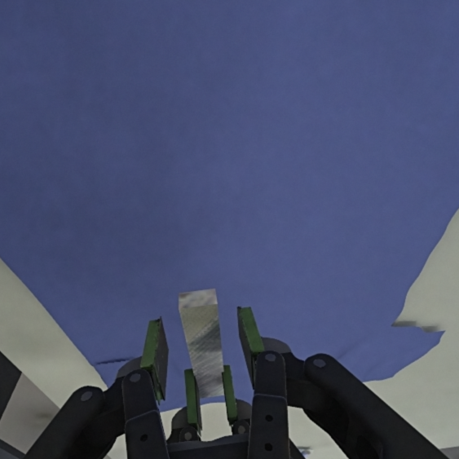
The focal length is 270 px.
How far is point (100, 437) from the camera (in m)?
0.110
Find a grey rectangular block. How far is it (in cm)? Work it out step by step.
Location: (198, 339)
Edge pixels: (187, 346), (220, 341)
Span in the image = sqrt((220 - 187)^2 + (346 - 341)^2) = 33 px
Real span ≈ 2.2 cm
Depth = focal length * real span / span in the image = 270 * 2.2 / 33 = 18.0 cm
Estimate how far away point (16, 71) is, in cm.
17.4
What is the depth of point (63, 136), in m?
0.199
